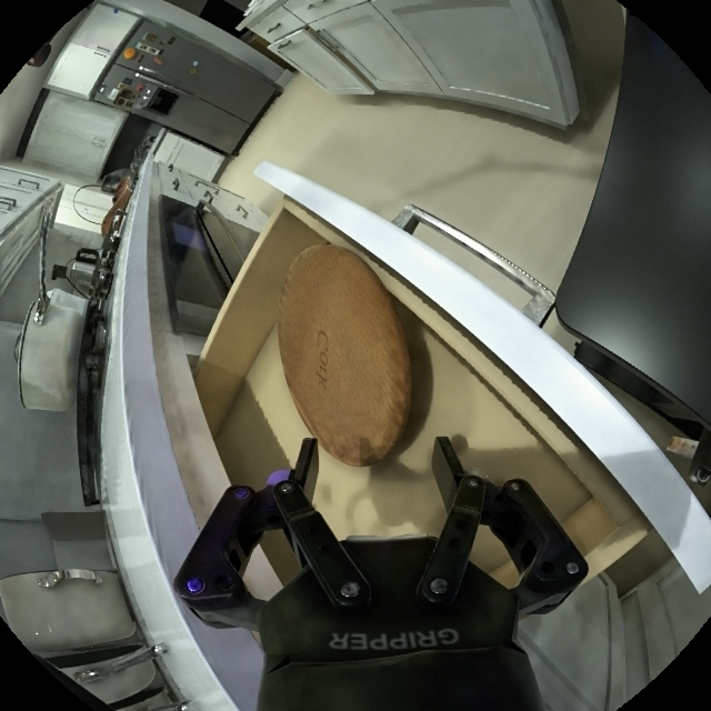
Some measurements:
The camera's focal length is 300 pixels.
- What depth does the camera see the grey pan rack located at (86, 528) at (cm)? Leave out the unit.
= 38.6
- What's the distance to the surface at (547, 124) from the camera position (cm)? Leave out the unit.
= 79.2
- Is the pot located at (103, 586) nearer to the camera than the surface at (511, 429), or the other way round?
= surface at (511, 429)
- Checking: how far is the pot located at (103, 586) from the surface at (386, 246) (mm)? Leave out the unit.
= 613
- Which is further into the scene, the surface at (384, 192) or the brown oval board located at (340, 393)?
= surface at (384, 192)
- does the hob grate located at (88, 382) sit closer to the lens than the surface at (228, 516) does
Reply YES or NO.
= NO
